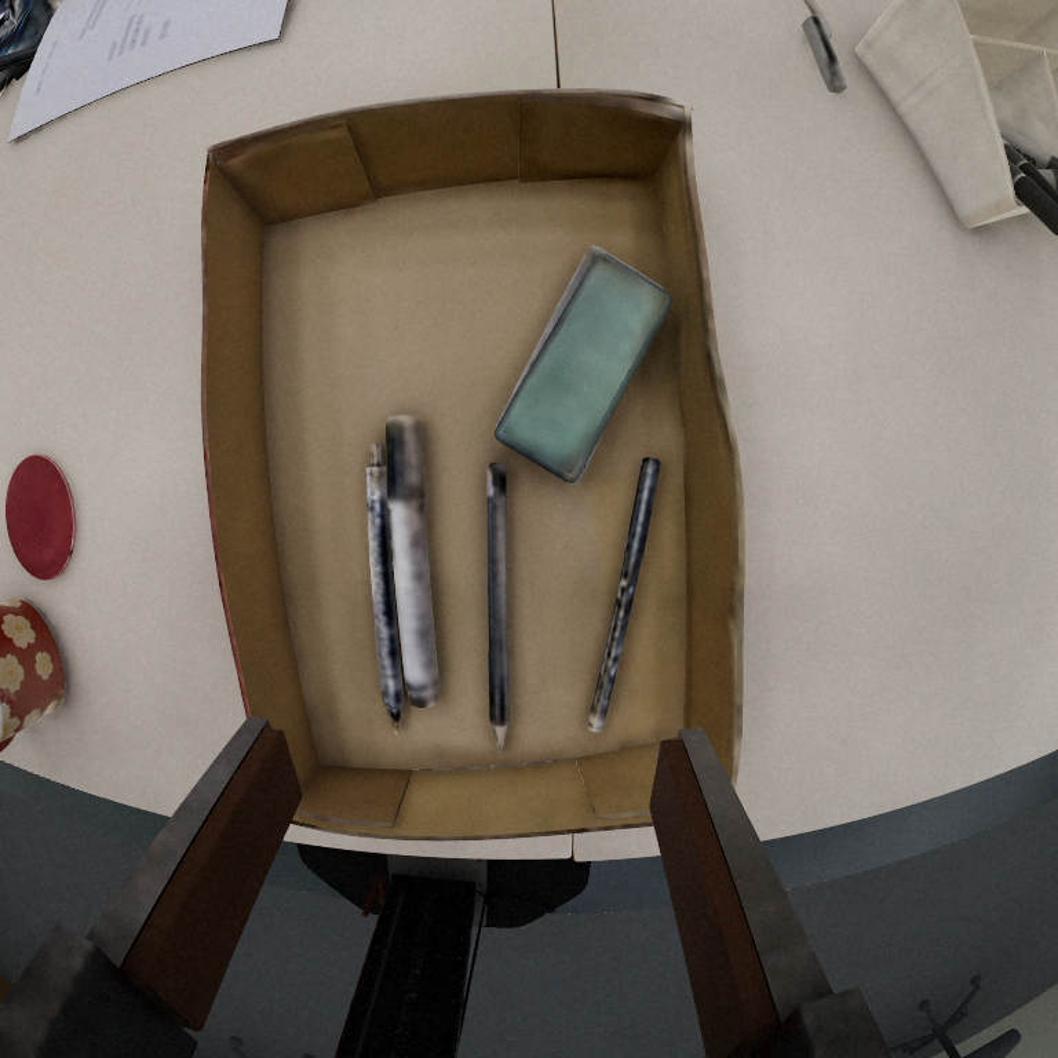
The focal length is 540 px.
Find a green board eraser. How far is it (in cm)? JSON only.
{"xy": [559, 401], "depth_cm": 23.3}
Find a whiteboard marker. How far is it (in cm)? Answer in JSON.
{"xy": [413, 555], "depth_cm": 25.7}
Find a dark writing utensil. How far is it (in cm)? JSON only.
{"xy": [499, 656], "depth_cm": 27.0}
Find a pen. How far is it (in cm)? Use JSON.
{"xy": [387, 648], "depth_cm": 26.9}
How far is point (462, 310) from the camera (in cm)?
25.8
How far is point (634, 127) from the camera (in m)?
0.200
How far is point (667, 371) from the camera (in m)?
0.262
